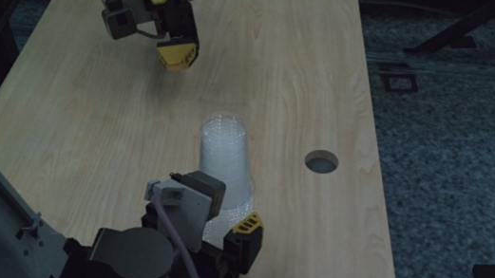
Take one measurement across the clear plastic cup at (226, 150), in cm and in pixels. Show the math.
Physical size ≈ 10.9 cm
Opposite edges: (222, 111), (234, 207)
Size in pixels = √((234 − 222)² + (207 − 111)²) = 97 px
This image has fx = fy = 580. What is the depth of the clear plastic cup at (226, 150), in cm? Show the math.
Depth = focal length × physical size ÷ size in pixels = 580 × 10.9 ÷ 97 = 65.2 cm
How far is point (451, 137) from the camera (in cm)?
180.6
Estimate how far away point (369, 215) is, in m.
0.779
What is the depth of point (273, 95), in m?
0.950
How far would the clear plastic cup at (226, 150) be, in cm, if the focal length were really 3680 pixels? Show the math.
Depth = focal length × physical size ÷ size in pixels = 3680 × 10.9 ÷ 97 = 413.5 cm
